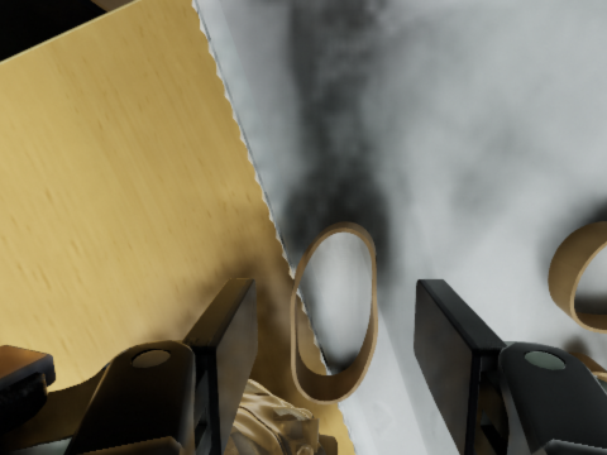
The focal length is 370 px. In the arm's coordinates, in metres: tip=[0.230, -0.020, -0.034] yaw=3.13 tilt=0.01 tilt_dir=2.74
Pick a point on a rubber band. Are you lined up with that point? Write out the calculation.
Rubber band: at (564, 274)
Where the gripper would land: (333, 295)
Offset right in the picture ≈ 0.071 m
Offset up in the picture ≈ 0.006 m
Picture right, in the arm's axes = (cos(yaw), sin(yaw)) = (cos(3.13), sin(3.13)) = (-1.000, 0.012)
Picture up, in the arm's axes = (-sin(yaw), cos(yaw)) = (-0.012, -1.000)
Move = offset right × picture right + offset up × picture up = 0.071 × (-1.000, 0.012) + 0.006 × (-0.012, -1.000) = (-0.071, -0.005) m
Goal = tip + move = (0.230, -0.020) + (-0.071, -0.005) = (0.159, -0.025) m
Distance to move = √((-0.071)² + (-0.005)²) = 0.071 m
Lined up (within 0.02 m)? 0.071 ≥ 0.02, so no
